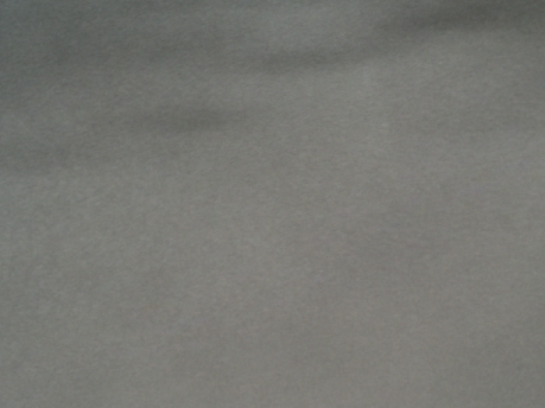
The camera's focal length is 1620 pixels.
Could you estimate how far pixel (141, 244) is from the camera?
62.3 cm

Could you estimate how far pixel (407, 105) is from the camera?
61.0 cm

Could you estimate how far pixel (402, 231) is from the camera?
56.7 cm

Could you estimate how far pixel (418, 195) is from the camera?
57.5 cm

